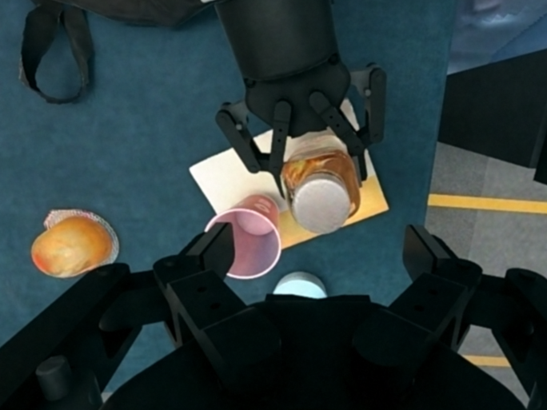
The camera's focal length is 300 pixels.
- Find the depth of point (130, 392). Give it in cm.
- About 6.2 centimetres
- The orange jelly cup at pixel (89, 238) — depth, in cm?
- About 42.3 centimetres
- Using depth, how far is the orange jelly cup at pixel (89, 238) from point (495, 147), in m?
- About 0.580 metres
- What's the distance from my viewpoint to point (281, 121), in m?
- About 0.233 metres
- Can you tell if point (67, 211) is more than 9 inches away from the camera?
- Yes
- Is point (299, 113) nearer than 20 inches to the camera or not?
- Yes
